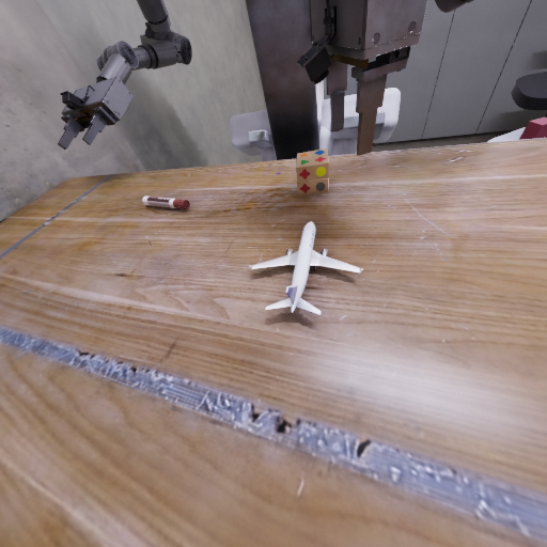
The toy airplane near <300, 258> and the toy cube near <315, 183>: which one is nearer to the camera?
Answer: toy airplane
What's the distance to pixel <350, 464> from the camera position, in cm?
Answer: 15
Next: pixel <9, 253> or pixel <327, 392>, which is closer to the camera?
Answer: pixel <327, 392>
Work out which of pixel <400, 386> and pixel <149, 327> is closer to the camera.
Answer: pixel <400, 386>
